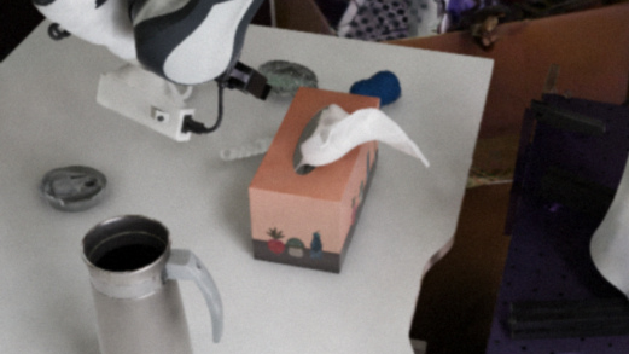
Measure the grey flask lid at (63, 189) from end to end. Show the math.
Actual size ≈ 9.5 cm
Edge pixels: (37, 189), (107, 189)
Apparent size = 107 - 37 = 70 px
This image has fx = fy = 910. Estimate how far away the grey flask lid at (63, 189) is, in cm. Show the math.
Distance = focal length × actual size / apparent size = 910 × 9.5 / 70 = 123.5 cm
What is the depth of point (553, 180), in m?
1.15
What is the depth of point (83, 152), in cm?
134.7
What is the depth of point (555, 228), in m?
1.13
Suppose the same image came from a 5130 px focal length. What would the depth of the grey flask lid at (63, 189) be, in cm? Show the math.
Distance = focal length × actual size / apparent size = 5130 × 9.5 / 70 = 696.2 cm
